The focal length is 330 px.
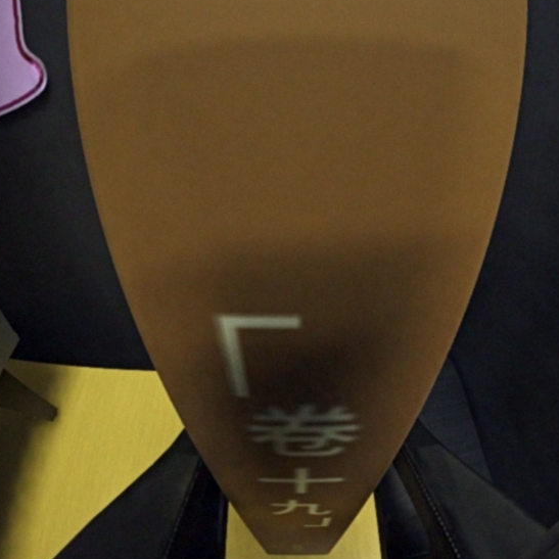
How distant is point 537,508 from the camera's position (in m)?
0.526

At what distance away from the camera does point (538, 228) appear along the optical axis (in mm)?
459

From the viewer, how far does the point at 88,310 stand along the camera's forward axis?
1.649 feet

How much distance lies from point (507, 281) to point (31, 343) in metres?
0.993

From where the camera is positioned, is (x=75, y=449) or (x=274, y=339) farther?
(x=75, y=449)

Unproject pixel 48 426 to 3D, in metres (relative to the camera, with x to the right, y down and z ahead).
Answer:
(-0.281, 0.181, 0.308)

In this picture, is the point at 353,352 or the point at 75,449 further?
the point at 75,449

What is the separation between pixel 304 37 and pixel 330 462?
0.227 ft

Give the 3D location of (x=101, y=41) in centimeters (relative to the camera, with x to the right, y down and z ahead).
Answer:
(-1.5, -2.0, 2.0)

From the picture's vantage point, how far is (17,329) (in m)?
0.481

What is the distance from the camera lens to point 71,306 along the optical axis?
1.593 ft

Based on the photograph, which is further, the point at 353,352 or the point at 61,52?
the point at 61,52

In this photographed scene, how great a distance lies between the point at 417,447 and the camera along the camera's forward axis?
0.062 meters

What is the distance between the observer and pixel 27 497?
0.765 ft

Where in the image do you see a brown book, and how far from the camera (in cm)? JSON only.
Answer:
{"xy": [301, 346], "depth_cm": 3.9}

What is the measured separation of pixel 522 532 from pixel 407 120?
6.4 centimetres

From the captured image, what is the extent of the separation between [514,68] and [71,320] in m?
0.628

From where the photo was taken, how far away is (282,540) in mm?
125
